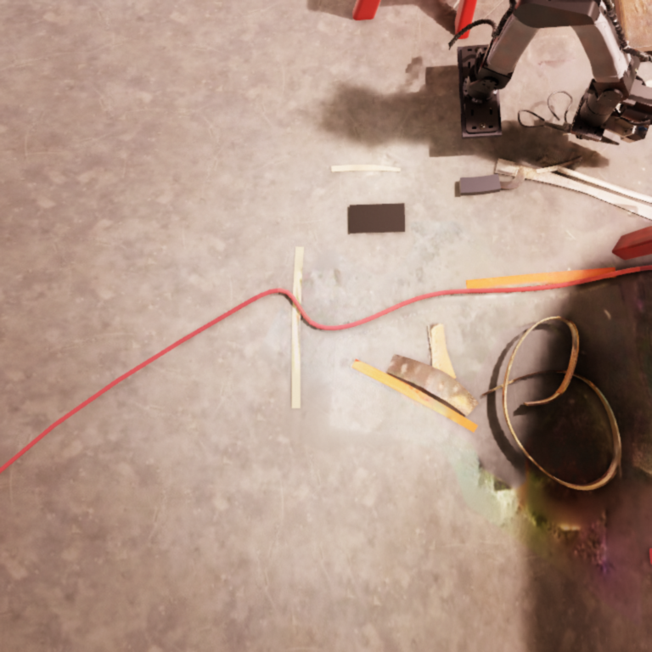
Query: what is distance of the long pale strip at pixel (611, 200) to the camera
Result: approx. 5.1 ft
Query: depth of the spot at pixel (466, 390)
Result: approx. 5.0 ft
Query: How far off is the brown mottled curved strip at pixel (415, 370) from whoever took this picture?
Result: approx. 5.0 ft
Query: Tell me how far into the scene the orange strip at pixel (356, 362) sits, measured from the camera.
Result: approx. 5.1 ft
Query: Estimate the distance from the camera to the spot at pixel (184, 337).
Result: approx. 5.2 ft
Query: how far away is the spot at pixel (468, 409) from the camera in this shot
Result: approx. 5.0 ft
